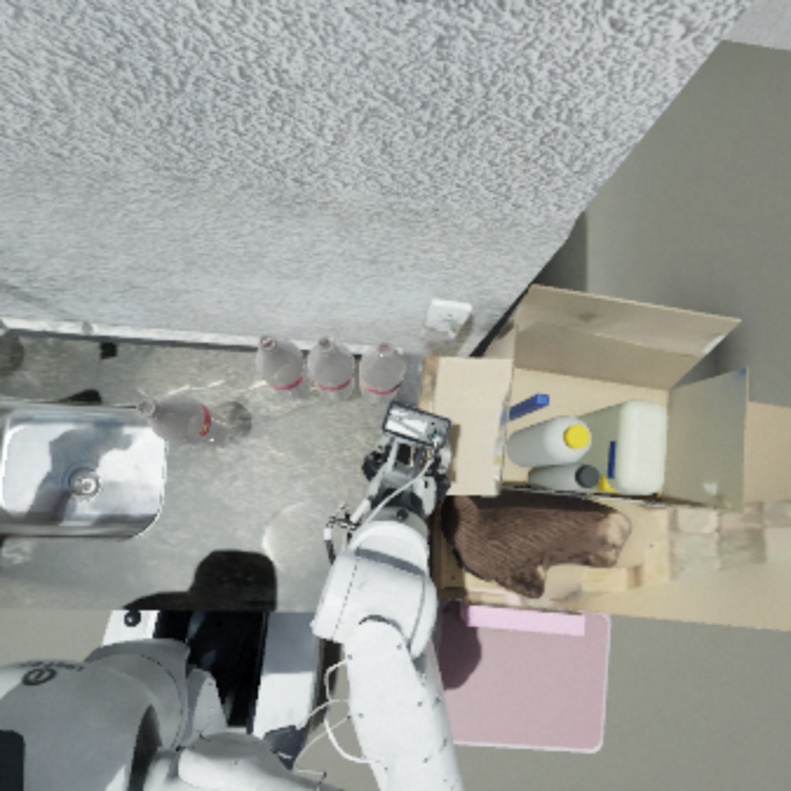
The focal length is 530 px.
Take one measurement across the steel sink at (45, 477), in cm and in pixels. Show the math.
Actual span ≈ 27.5 cm
Edges: (43, 539), (48, 399)
Span in pixels = √((48 - 43)² + (539 - 399)²) = 140 px
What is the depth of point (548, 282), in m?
2.180
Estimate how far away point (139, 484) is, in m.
1.198
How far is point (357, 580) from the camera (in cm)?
46.9
